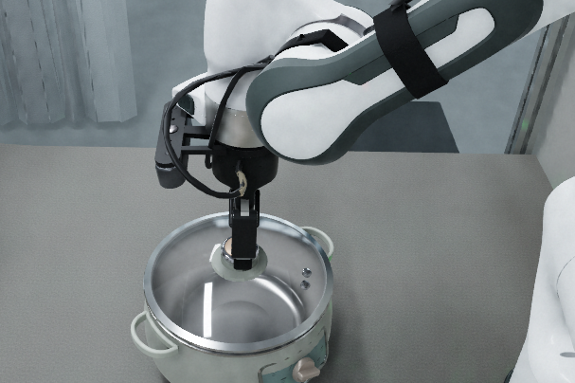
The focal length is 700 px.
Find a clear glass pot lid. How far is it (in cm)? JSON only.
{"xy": [283, 282], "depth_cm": 88.5}
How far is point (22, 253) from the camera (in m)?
1.122
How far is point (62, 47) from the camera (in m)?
2.395
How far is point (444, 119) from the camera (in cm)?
196.3
